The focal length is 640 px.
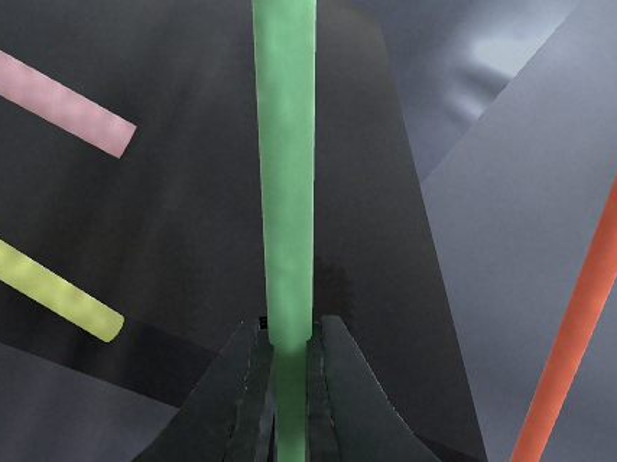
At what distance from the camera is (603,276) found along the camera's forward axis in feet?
0.38

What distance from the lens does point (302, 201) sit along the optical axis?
71 mm

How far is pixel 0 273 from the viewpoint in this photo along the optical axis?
4.50 inches

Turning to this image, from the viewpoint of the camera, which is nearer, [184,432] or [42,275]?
[184,432]

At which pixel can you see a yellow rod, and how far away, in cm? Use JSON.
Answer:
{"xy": [39, 289], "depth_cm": 11.8}

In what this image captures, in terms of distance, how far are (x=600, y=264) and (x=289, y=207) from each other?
7.0 centimetres

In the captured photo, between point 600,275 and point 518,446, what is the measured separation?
0.06 metres

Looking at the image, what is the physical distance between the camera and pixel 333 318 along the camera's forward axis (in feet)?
0.31

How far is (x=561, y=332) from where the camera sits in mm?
128

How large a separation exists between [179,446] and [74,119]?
0.06m

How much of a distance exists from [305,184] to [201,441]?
0.094ft

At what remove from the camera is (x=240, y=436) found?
6.2cm

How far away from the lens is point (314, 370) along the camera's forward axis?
0.08m

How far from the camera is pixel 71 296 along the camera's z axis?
12.1 centimetres

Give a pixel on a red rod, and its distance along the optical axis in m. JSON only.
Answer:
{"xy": [549, 397], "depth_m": 0.137}

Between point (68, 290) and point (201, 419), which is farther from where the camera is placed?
point (68, 290)

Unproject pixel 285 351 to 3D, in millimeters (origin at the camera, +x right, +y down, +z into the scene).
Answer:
(-3, 16, 86)

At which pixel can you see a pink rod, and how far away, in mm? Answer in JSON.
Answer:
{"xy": [57, 106], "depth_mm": 97}

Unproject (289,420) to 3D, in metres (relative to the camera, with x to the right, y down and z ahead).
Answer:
(-0.003, 0.028, 0.095)

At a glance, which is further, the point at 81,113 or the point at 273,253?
the point at 81,113
